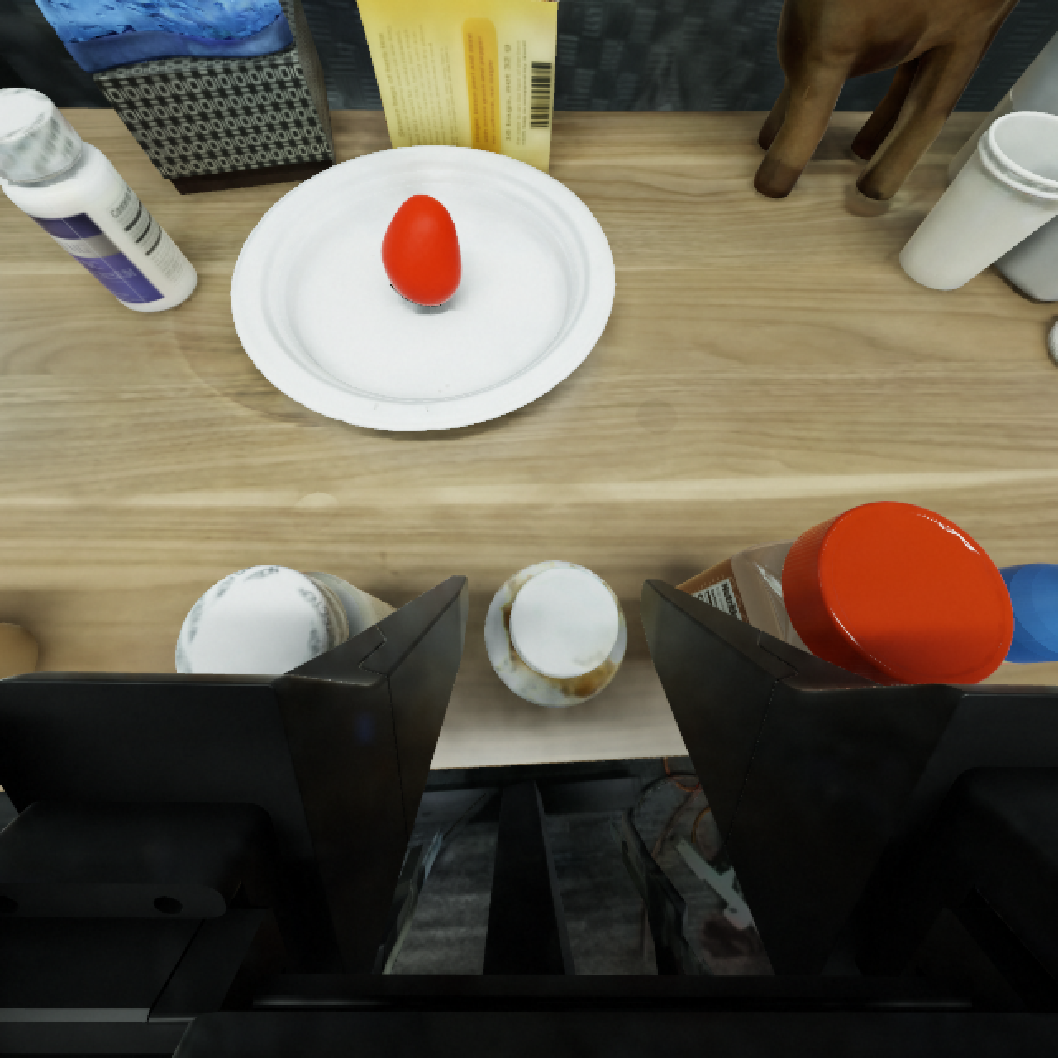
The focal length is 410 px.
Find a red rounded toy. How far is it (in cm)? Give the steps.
Location: (410, 238)
Endpoints: (381, 259), (459, 244)
Size in pixels = sqrt((459 - 381)^2 + (259 - 244)^2) = 79 px
True size: about 4.3 cm
Distance = focal length * true size / size in pixels = 410 * 4.3 / 79 = 22.3 cm
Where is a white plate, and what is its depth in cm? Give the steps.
Location: (395, 376)
Endpoints: (231, 288), (614, 288)
Size in pixels = 614 - 231 = 383 px
True size: about 21.4 cm
Distance = focal length * true size / size in pixels = 410 * 21.4 / 383 = 22.9 cm
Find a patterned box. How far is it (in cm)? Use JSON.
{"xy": [200, 119], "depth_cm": 24.7}
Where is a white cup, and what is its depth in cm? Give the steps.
Location: (1009, 210)
Endpoints: (955, 177), (1033, 231)
Size in pixels = sqrt((1033 - 955)^2 + (231 - 177)^2) = 95 px
True size: about 5.1 cm
Distance = focal length * true size / size in pixels = 410 * 5.1 / 95 = 22.0 cm
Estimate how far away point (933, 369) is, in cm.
24.7
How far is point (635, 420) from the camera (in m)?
0.230
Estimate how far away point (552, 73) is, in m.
0.249
